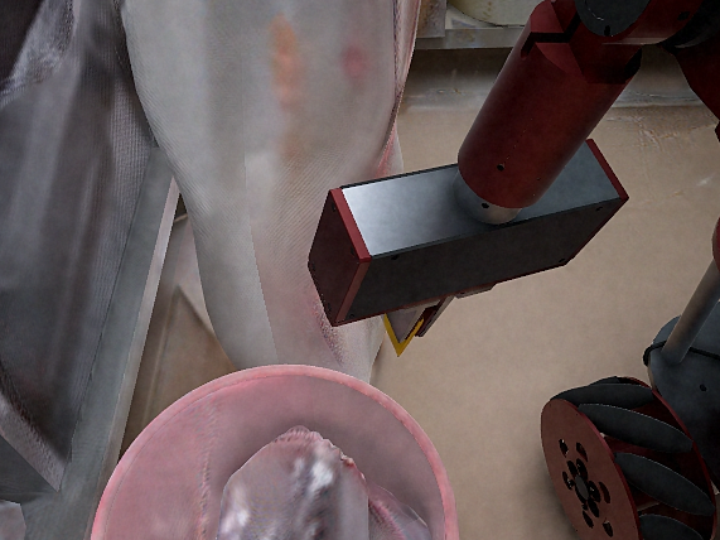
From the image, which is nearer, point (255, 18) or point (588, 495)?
point (255, 18)

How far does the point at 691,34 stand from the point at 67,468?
619mm

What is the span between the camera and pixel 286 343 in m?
0.734

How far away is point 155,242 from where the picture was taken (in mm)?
824

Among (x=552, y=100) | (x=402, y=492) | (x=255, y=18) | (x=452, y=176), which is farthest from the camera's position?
(x=402, y=492)

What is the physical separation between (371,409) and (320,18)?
31.0 centimetres

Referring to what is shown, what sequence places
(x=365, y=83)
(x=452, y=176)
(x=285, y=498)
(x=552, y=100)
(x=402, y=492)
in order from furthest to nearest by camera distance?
(x=402, y=492) > (x=285, y=498) > (x=365, y=83) > (x=452, y=176) > (x=552, y=100)

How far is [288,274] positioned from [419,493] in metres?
0.227

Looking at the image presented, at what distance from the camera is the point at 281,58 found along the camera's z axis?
0.525 metres

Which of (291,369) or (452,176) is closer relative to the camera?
(452,176)

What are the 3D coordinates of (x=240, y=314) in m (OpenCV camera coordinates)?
(-0.122, 0.045, 0.728)

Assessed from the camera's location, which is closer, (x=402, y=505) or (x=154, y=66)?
(x=154, y=66)

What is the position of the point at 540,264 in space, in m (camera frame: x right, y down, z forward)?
(0.107, -0.003, 0.430)

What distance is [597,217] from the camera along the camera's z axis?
0.396 m

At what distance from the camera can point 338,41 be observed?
20.60 inches

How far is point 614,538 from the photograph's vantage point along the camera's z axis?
64.8 cm

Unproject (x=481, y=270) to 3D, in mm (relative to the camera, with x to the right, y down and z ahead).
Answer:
(67, 0, 401)

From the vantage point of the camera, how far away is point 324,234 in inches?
14.52

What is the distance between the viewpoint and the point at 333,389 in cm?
60.8

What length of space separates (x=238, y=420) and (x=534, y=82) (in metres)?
0.449

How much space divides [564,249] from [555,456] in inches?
14.87

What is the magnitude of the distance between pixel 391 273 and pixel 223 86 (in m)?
0.259

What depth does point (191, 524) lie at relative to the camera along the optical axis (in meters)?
0.665
